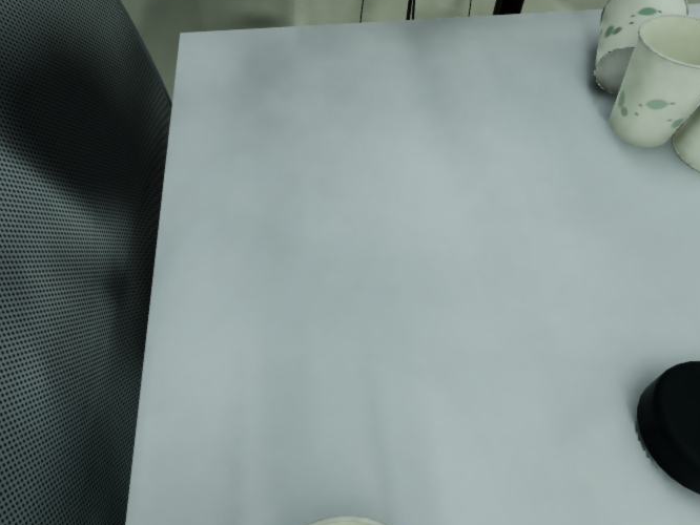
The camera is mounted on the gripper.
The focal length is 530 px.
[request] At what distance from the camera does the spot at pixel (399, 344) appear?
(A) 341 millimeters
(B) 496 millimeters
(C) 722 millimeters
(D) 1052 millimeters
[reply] A
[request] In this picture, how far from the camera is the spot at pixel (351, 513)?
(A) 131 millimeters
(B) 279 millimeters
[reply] B
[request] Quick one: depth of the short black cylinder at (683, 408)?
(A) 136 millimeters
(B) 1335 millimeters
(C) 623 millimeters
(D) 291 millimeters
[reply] D
